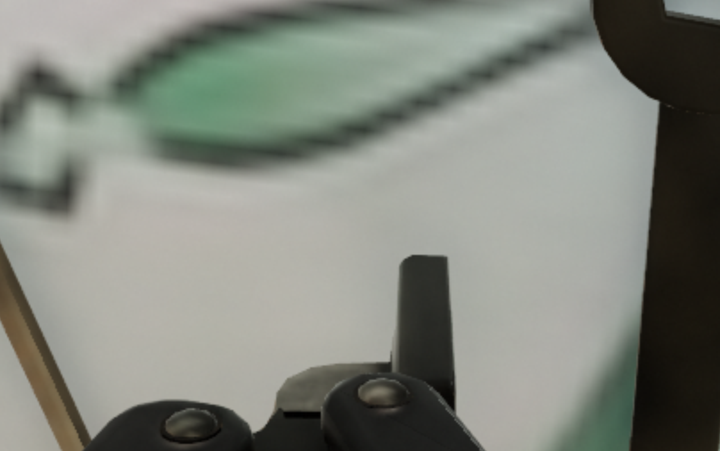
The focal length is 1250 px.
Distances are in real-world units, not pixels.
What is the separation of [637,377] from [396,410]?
7.5cm

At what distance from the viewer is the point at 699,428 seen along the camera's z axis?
7.21 inches

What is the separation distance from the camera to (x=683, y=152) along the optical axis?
169 millimetres

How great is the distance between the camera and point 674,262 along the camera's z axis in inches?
6.88

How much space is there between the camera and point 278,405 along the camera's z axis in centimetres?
13.1

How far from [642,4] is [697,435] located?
0.065 m

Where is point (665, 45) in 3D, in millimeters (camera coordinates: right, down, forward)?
(40, -24, 163)

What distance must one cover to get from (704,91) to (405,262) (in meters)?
0.047

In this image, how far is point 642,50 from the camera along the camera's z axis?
0.164 metres

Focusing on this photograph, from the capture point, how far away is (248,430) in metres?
0.117

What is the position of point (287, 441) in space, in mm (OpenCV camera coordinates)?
(-7, 21, 124)

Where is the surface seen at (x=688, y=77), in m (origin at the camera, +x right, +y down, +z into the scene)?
(0.044, -0.020, 0.165)

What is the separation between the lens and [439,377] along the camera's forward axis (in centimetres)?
13.0

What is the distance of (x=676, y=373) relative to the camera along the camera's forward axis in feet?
0.592

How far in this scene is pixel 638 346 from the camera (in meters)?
0.182

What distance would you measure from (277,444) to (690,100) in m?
0.077

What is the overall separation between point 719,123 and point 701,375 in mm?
38
